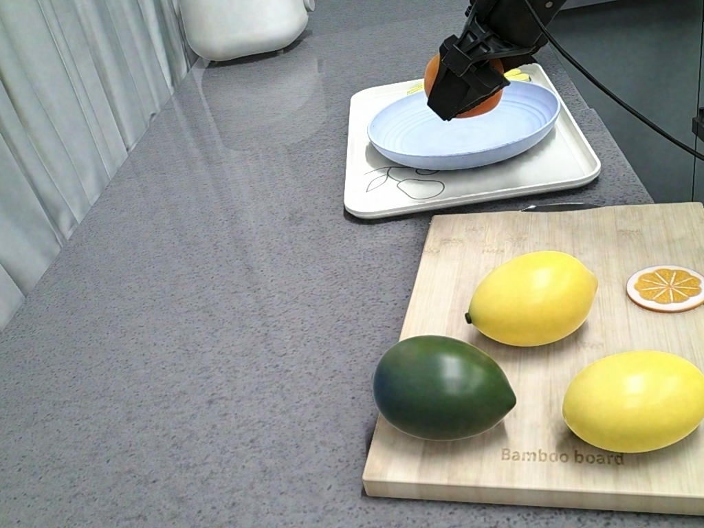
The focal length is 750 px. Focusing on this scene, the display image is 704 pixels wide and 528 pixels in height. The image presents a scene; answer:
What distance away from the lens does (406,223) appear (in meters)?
0.739

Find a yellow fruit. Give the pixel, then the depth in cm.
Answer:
(613, 411), 40.0 cm

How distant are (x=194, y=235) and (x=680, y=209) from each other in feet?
1.568

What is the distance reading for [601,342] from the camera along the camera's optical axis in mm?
513

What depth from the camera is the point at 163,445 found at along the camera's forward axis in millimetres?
533

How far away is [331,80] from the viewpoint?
116.9 cm

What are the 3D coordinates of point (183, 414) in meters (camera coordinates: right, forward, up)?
(-0.125, 0.557, -0.112)

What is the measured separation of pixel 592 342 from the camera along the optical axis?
1.690ft

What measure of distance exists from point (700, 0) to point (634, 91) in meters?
0.202

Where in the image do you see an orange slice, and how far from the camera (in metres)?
[681,287], 0.542 metres

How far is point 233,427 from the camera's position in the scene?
1.754 feet

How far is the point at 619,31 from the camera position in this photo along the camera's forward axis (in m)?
1.468

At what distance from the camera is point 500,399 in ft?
1.422

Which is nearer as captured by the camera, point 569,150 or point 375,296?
point 375,296

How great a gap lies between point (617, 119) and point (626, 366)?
1.273 m

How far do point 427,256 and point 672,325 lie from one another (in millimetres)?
211

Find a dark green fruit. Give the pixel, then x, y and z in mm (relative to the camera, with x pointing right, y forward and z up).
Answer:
(441, 394), at (51, 426, -75)

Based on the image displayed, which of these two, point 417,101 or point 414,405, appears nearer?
point 414,405

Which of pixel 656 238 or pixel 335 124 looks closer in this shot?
pixel 656 238

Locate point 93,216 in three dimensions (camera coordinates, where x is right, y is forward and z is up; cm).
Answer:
(-31.0, 89.6, 5.7)

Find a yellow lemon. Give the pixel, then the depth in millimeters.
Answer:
(524, 287), 488 millimeters
